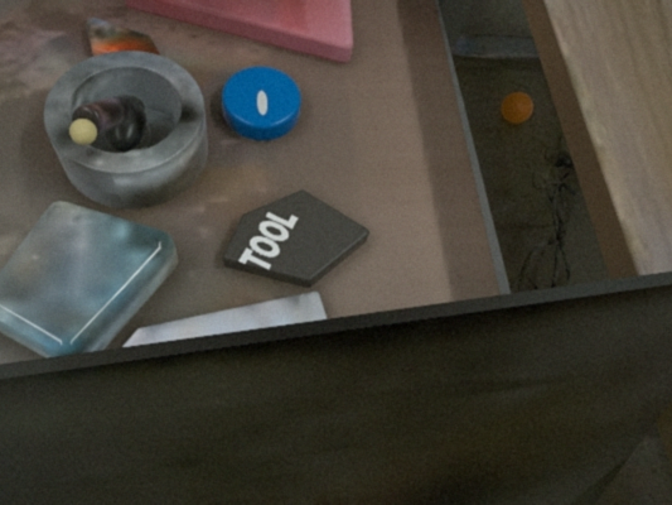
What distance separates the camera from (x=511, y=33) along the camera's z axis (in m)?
1.610

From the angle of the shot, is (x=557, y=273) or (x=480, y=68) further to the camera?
(x=480, y=68)

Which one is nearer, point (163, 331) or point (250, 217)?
point (163, 331)

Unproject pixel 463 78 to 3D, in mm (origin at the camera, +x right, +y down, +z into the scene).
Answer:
(336, -459, 1599)

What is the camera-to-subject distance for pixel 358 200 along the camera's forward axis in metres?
0.459

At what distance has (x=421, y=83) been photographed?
52.1 cm

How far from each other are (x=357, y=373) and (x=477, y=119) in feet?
4.653

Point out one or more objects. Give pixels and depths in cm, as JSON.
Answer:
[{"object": "dark grey pentagonal block", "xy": [278, 249], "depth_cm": 41.3}, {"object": "orange ball", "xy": [517, 102], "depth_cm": 148.7}, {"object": "blue tin", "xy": [274, 96], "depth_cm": 46.8}, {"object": "pale teal container", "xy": [56, 304], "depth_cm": 35.0}]

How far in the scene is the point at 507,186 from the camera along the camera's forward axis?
145.7 centimetres

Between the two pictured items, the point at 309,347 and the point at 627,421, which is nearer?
the point at 309,347

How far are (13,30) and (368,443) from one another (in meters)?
0.456

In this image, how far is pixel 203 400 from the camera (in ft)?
0.701

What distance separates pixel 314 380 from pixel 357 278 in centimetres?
21.3

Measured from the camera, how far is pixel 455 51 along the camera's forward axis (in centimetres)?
157.3

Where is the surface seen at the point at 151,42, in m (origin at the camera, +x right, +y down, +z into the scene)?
(-0.151, -0.172, 0.486)

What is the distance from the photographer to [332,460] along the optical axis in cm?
25.2

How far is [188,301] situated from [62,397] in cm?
20.6

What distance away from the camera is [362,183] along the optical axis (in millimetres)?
466
